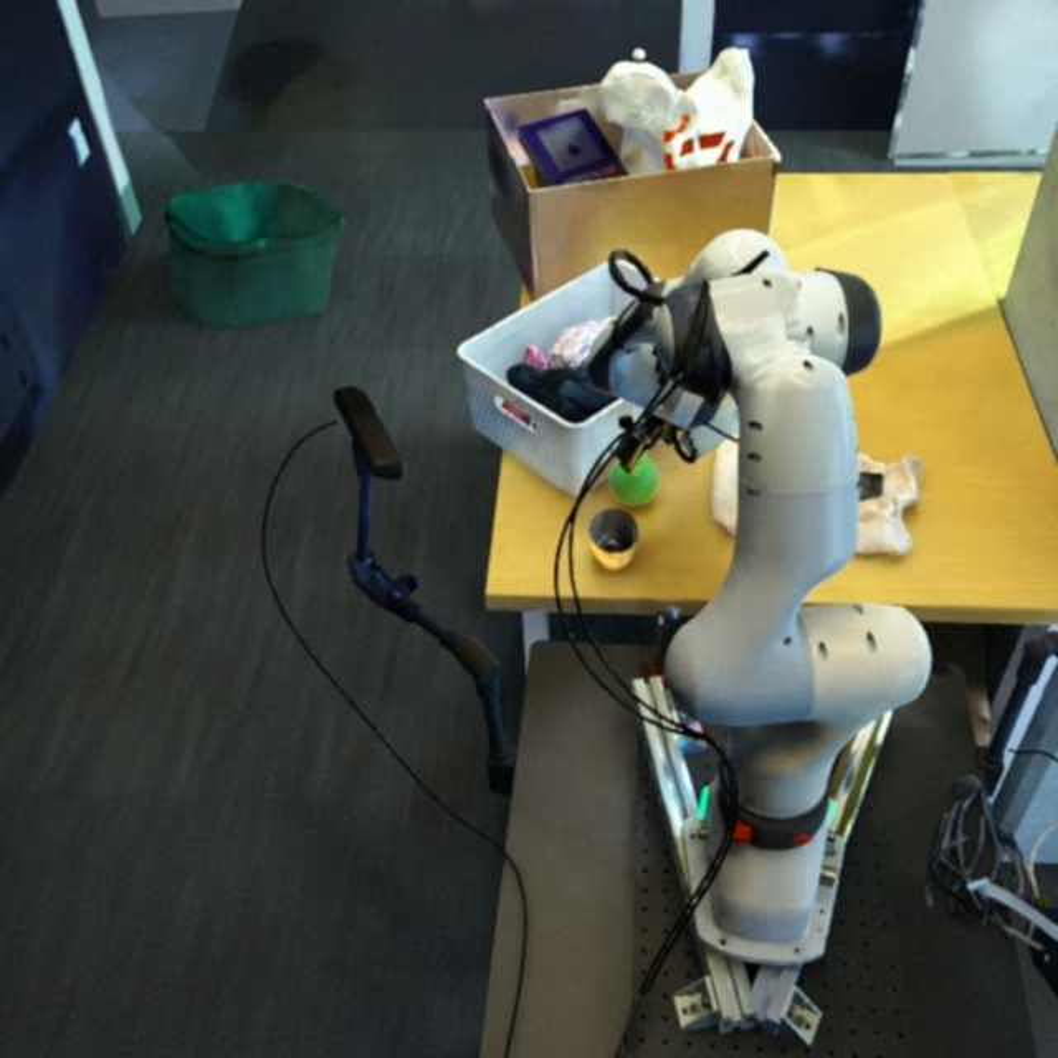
Tell me which of the metal cup and the green bin @ (263, 248) is more distant from the lens.
the green bin
Width of the metal cup greater than 0.1 feet?
yep
Can you measure the metal cup @ (615, 534) to the green bin @ (263, 248)?
6.4 feet
